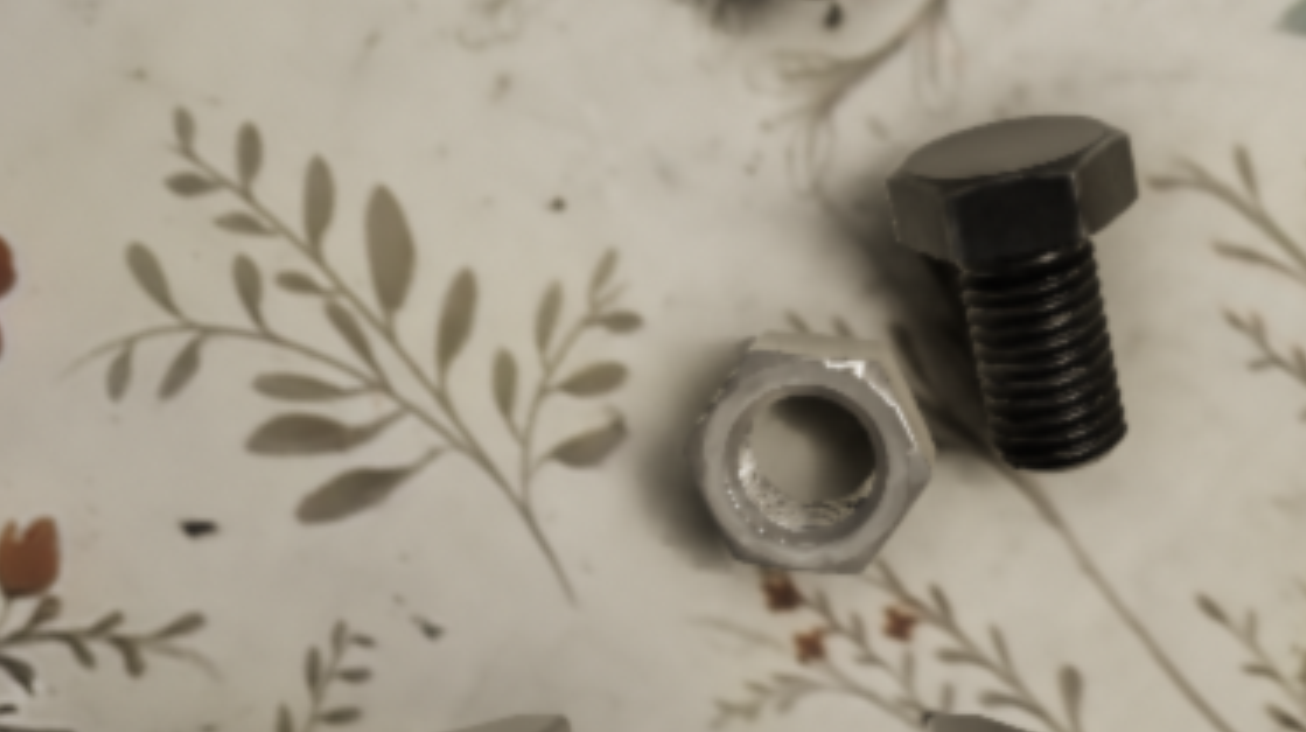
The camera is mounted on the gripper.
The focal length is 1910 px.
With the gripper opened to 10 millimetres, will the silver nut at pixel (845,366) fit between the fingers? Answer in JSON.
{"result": false}
